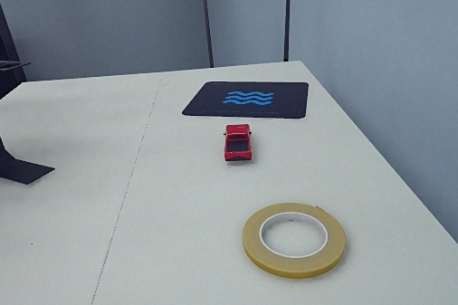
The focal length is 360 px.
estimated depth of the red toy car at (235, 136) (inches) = 23.5
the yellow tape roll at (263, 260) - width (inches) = 4.5
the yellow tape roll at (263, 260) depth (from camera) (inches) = 15.1
